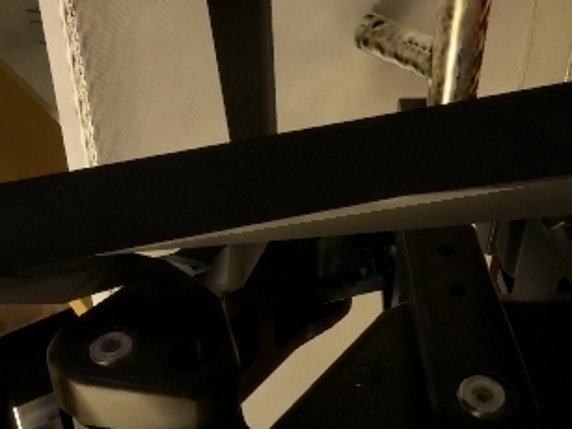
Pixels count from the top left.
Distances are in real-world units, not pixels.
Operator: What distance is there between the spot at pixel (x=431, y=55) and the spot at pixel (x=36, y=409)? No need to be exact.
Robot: 11 inches.
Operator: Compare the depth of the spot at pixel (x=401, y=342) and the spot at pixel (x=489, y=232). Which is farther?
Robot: The spot at pixel (x=489, y=232).
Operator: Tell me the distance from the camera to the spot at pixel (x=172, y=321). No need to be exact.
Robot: 4 inches.
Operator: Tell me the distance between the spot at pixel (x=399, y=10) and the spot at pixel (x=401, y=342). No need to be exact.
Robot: 4 inches.
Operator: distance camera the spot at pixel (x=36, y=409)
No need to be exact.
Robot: 13 inches.
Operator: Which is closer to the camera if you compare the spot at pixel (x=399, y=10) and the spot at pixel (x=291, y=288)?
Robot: The spot at pixel (x=291, y=288).
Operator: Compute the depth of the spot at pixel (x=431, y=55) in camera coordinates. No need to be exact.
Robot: 6 inches.
